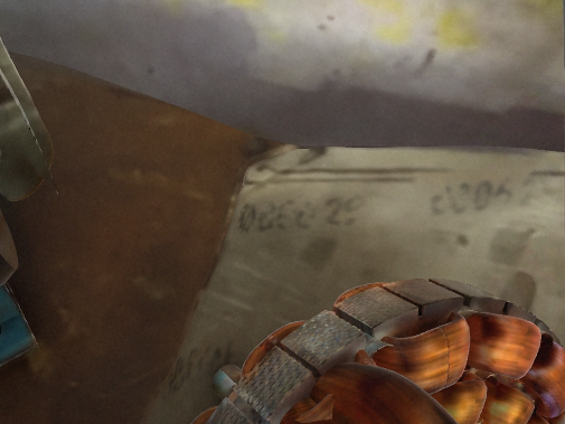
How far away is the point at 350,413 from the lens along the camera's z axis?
131mm

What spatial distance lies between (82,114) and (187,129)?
1.96 inches

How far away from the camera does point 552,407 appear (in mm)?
178

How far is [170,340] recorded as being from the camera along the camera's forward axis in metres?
0.27

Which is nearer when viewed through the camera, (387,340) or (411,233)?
(387,340)

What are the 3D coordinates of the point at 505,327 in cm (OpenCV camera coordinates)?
(5.1, 2.6, 15.9)

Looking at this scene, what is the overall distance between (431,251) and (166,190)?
11.5 cm

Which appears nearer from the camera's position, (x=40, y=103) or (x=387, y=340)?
(x=387, y=340)

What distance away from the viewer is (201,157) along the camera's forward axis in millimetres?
310

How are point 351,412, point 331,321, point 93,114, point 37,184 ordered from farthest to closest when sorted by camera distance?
point 93,114 > point 37,184 > point 331,321 > point 351,412

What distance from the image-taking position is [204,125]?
319 millimetres

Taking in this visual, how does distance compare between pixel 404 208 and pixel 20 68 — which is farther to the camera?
pixel 20 68

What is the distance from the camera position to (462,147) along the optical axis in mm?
270

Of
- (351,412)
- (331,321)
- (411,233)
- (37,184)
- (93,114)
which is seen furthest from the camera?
(93,114)

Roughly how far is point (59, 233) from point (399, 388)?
0.20 metres

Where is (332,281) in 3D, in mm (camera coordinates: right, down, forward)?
(20, 27, 272)

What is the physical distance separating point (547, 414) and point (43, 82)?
0.26 metres

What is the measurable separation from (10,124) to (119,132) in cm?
10.5

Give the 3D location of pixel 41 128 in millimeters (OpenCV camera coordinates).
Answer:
(-80, -28, 231)

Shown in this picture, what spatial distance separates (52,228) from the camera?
0.949ft

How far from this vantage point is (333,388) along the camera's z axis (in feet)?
0.45

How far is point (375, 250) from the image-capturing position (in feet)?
0.90

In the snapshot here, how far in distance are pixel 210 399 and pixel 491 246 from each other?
0.12 m
